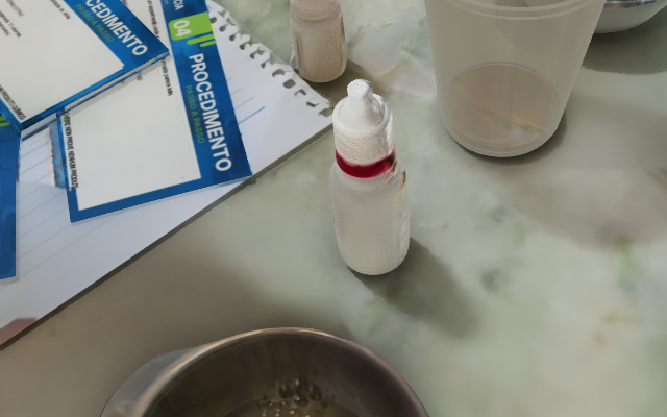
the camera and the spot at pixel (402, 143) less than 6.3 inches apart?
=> no
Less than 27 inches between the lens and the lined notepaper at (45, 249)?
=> yes
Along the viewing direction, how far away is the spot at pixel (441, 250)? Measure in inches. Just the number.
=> 13
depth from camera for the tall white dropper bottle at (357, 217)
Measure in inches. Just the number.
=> 11
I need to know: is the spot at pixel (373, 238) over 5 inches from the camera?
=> yes
